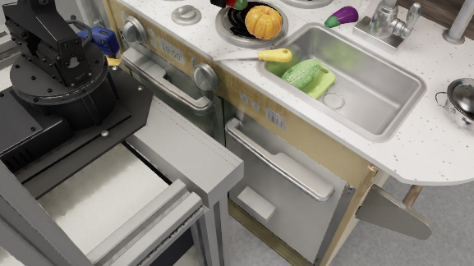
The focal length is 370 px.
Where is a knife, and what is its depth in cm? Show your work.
Pixel: (287, 56)
Endpoints: (216, 55), (291, 55)
Size in pixels = 291 - 216 = 75 px
True size ≈ 12.6 cm
Depth = focal length * true size / size in pixels = 370 * 12.6 / 75 = 62.2 cm
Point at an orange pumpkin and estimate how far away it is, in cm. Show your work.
Pixel: (253, 23)
Endpoints: (244, 19), (279, 28)
Size in pixels = sqrt((279 - 244)^2 + (28 - 19)^2) = 36 px
True size ≈ 6.1 cm
Depth = focal length * true size / size in pixels = 370 * 6.1 / 36 = 62.7 cm
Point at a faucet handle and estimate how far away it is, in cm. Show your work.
Pixel: (399, 29)
Endpoints: (400, 36), (417, 2)
Size in pixels = sqrt((417 - 400)^2 + (36 - 2)^2) = 38 px
True size ≈ 6.9 cm
Depth = focal length * true size / size in pixels = 370 * 6.9 / 38 = 67.2 cm
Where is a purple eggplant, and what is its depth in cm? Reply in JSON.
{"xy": [335, 20], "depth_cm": 71.7}
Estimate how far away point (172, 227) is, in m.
0.416
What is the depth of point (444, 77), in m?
0.663
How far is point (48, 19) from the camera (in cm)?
38.1
